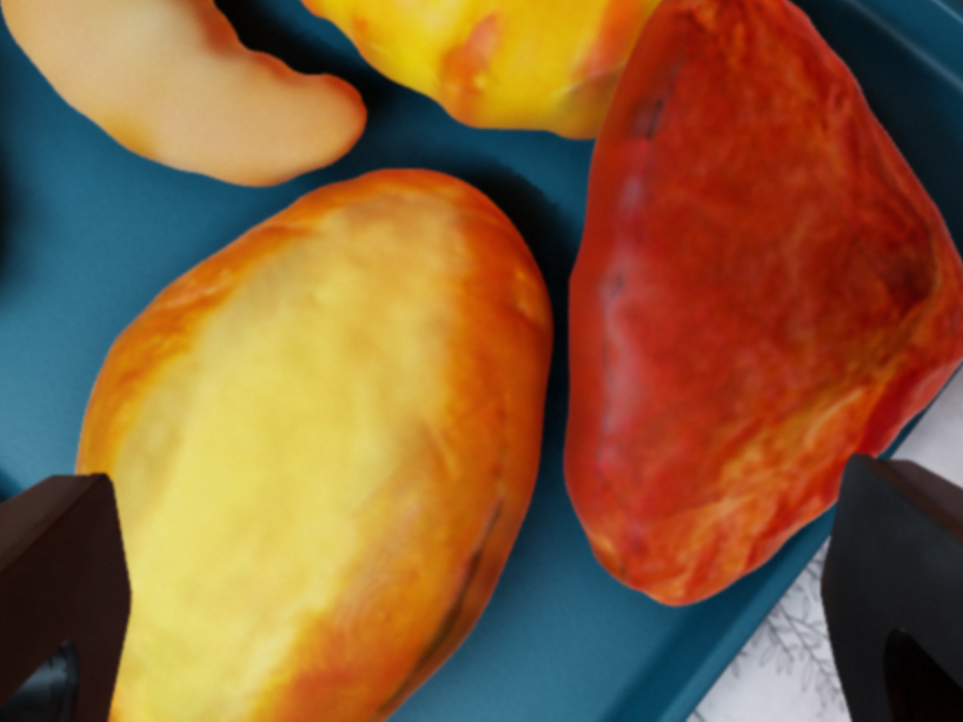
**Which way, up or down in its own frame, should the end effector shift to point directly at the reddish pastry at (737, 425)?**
Move the gripper down.

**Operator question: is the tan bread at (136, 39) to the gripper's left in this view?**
yep

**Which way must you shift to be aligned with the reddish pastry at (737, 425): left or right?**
Easy: right.

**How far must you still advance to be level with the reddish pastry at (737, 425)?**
Estimated 125 millimeters.

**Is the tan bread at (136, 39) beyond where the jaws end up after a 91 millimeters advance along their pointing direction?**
yep

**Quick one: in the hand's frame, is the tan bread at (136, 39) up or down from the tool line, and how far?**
It's 15 millimeters down.

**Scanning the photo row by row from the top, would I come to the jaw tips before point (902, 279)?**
Nope.

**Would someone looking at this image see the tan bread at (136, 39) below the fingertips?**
Nope.

